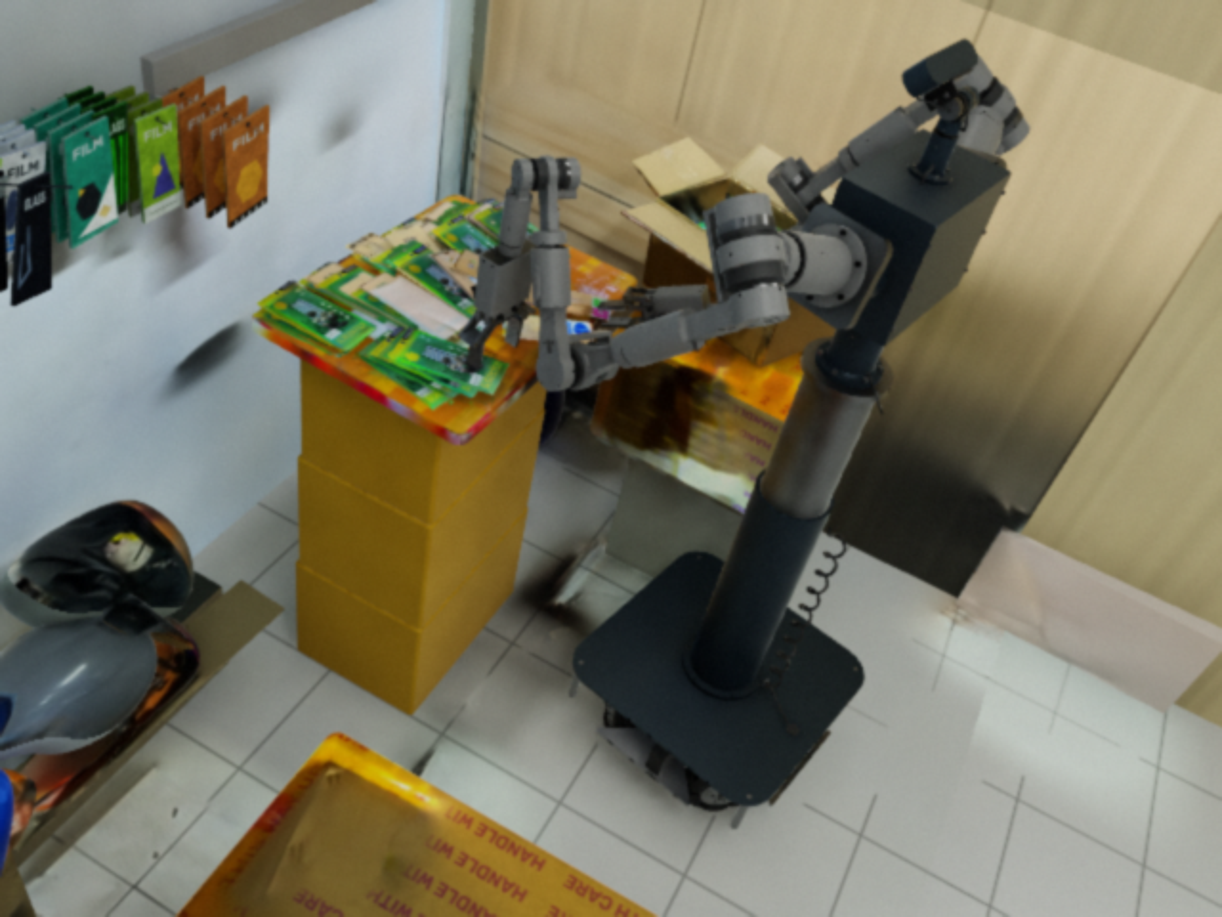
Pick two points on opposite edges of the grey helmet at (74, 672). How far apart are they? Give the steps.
Physical size ~ 23.4 cm
Opposite edges: (69, 621), (82, 746)
Size in the image = sqrt((82 - 69)**2 + (746 - 621)**2) = 126 px
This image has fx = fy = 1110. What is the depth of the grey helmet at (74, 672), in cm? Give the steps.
Distance = focal length * physical size / size in the image = 1110 * 23.4 / 126 = 206.1 cm
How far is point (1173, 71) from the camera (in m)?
2.17
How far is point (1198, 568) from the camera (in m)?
2.75
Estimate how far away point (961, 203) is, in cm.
161.6
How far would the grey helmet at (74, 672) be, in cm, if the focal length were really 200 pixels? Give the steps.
Distance = focal length * physical size / size in the image = 200 * 23.4 / 126 = 37.1 cm
